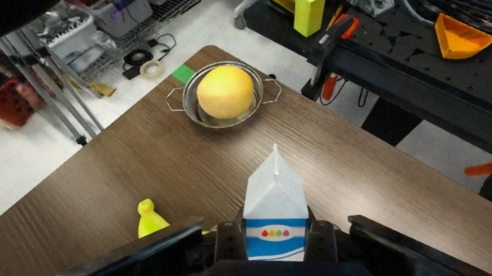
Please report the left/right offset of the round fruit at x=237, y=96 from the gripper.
41 millimetres left
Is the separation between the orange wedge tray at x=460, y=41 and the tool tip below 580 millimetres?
yes
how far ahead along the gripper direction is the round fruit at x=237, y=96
82 millimetres
